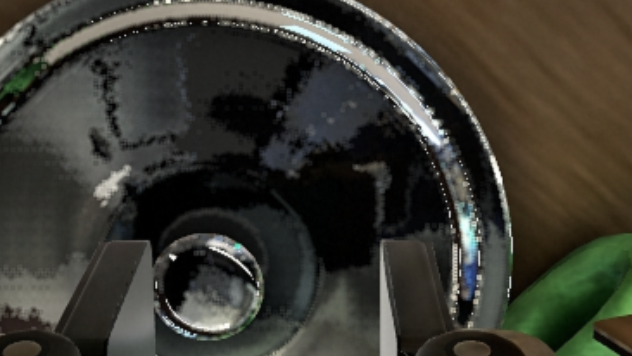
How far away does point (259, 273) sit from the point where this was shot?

182 mm

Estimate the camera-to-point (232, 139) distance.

184 mm

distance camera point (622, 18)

188 mm

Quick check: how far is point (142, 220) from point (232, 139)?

20 mm

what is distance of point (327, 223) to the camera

188 mm

